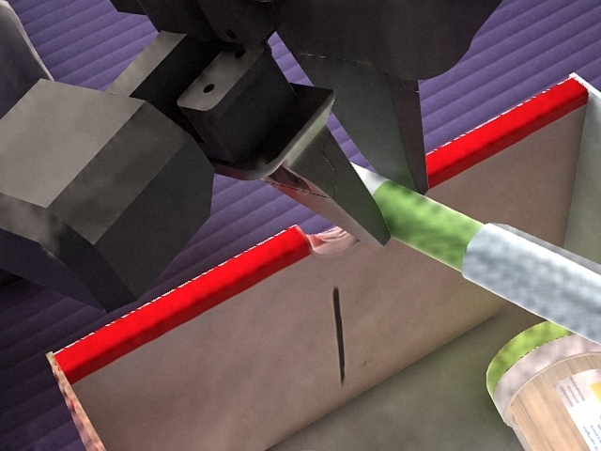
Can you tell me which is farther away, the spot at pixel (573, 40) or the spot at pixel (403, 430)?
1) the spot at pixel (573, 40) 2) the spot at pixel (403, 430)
1
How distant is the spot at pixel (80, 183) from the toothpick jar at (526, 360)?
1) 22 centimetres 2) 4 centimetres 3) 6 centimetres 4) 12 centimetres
1
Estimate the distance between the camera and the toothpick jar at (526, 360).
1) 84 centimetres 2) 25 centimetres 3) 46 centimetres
3
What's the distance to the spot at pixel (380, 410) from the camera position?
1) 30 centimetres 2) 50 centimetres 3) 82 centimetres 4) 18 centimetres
2
